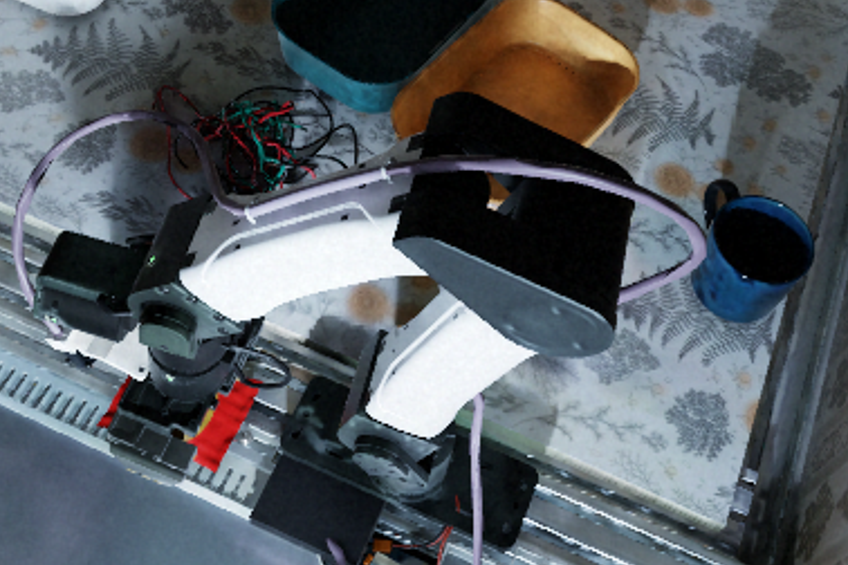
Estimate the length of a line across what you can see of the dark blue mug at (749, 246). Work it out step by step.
Physical size ≈ 11.7 cm
Opposite edges: (720, 317), (771, 197)
Size in the image = √((771 − 720)² + (317 − 197)²) = 130 px
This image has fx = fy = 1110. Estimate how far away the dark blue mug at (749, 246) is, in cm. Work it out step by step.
Distance from the camera = focal length × physical size / size in the image = 1110 × 11.7 / 130 = 99.9 cm
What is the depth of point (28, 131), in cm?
104.3
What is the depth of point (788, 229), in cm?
98.8
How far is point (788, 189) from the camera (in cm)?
109.1
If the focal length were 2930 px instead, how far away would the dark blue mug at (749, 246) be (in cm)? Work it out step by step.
Distance from the camera = focal length × physical size / size in the image = 2930 × 11.7 / 130 = 263.7 cm
